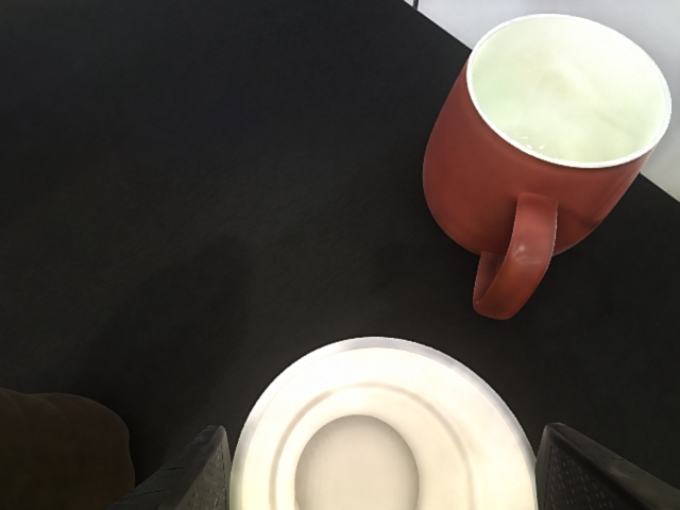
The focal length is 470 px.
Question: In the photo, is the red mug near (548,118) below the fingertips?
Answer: No.

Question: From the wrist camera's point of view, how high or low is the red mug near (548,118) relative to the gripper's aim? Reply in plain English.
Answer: Just 9.4 centimetres up.

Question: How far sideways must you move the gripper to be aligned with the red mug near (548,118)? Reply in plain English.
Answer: Something like 10.3 centimetres right.

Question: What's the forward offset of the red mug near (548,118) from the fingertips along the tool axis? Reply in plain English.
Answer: Roughly 16.4 centimetres ahead of the tips.

